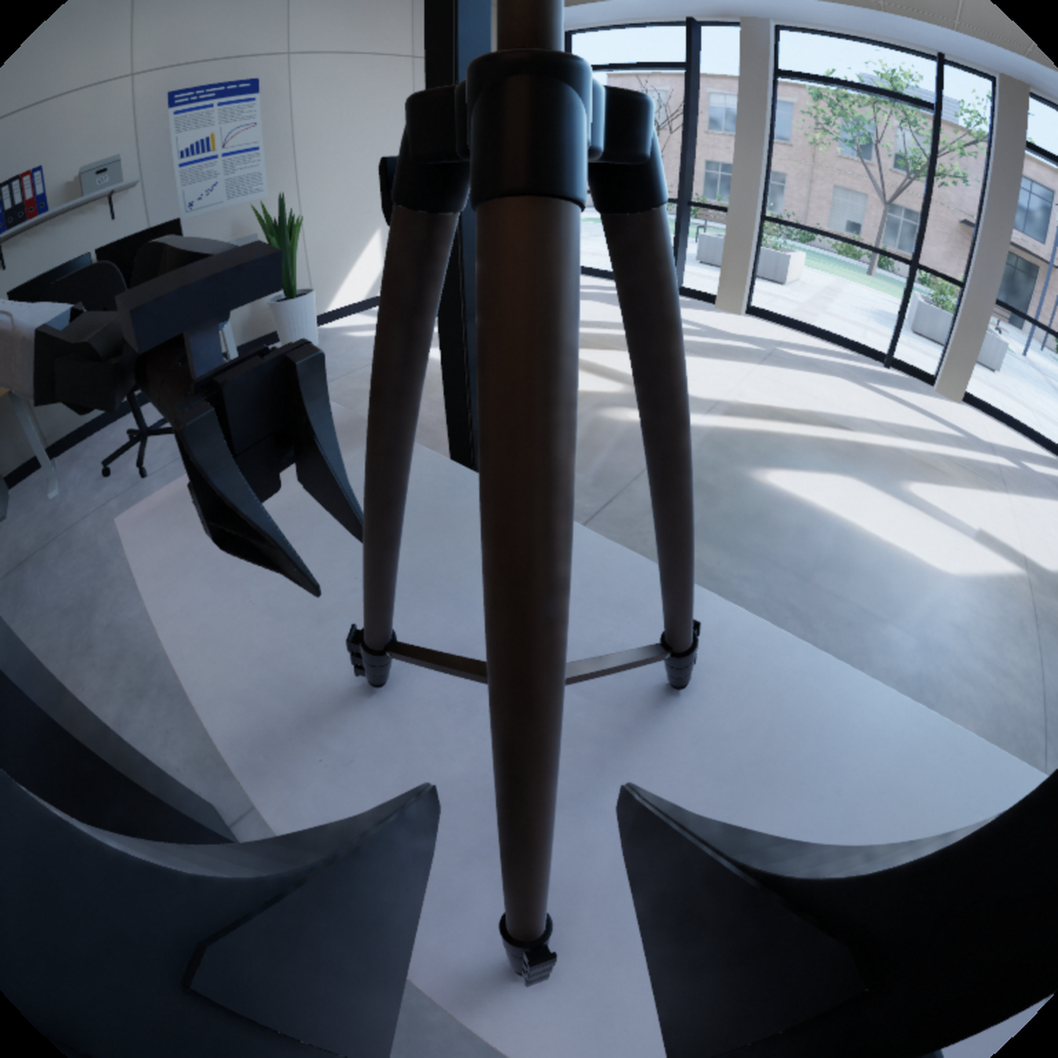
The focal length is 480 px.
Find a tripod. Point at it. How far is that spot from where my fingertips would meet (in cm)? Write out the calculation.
Where the fingertips would meet: at (528, 798), depth: about 10.7 cm
Tripod: at (559, 141), depth: about 6.1 cm
Ahead = object depth - fingertip depth = 6.1 - 10.7 = -4.6 cm
Right of the fingertips: about 0.5 cm
Down from the fingertips: about -13.0 cm
Straight-line distance = sqrt(ahead^2 + right^2 + down^2) = sqrt((-4.6)^2 + 0.5^2 + (-13.0)^2) = 13.8 cm
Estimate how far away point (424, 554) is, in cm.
48.9
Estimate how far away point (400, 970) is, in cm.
6.3
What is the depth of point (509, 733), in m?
0.110
